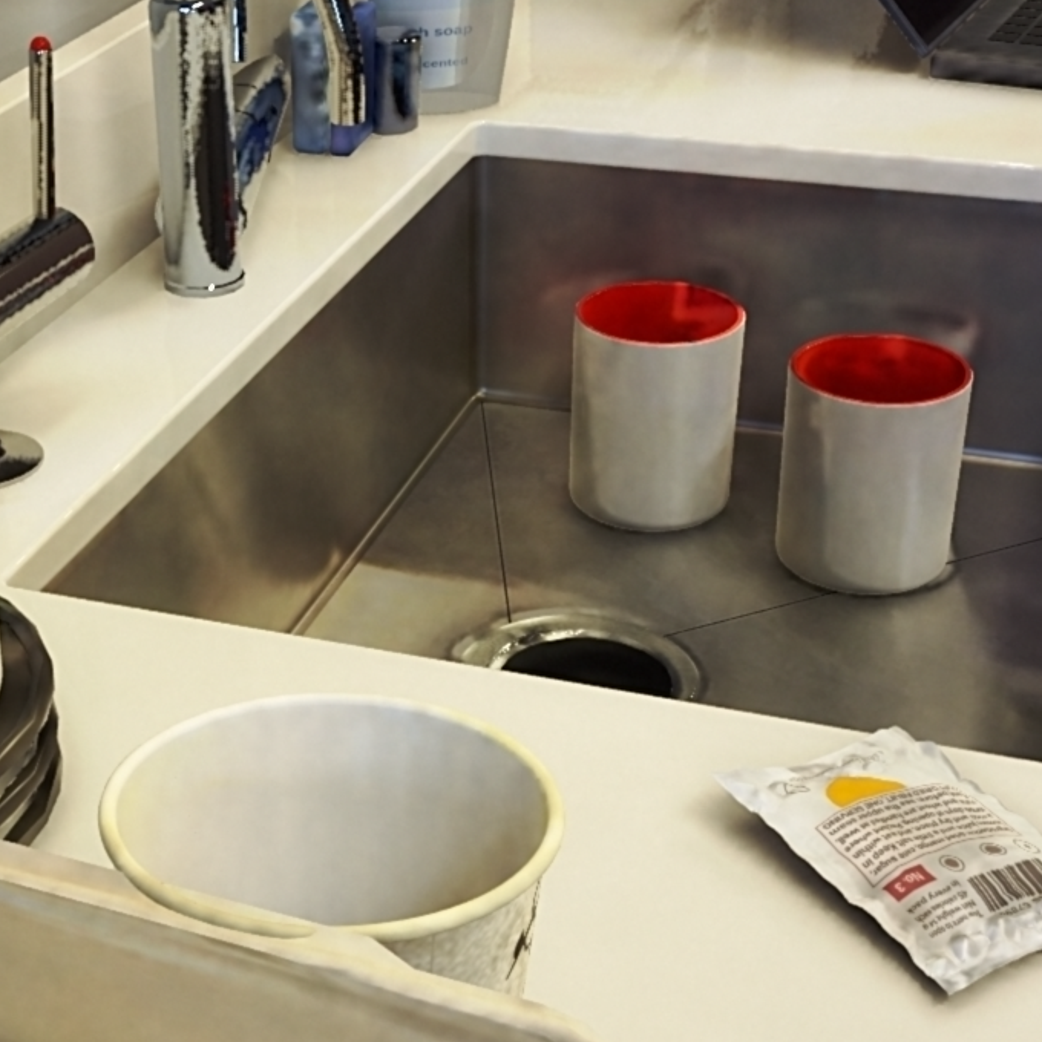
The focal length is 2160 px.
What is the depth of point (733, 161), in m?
1.155
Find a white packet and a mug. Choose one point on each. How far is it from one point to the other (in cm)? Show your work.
White packet: at (898, 849), depth ≈ 57.7 cm
Mug: at (662, 348), depth ≈ 106.9 cm
Offset across the image ≈ 19.7 cm
Depth offset = 106.9 − 57.7 = 49.2 cm
Straight-line distance = √(offset across the image² + depth offset²) = √(19.7² + 49.2²) = 53.0 cm
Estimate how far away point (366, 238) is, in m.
1.057
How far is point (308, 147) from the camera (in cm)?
115.1
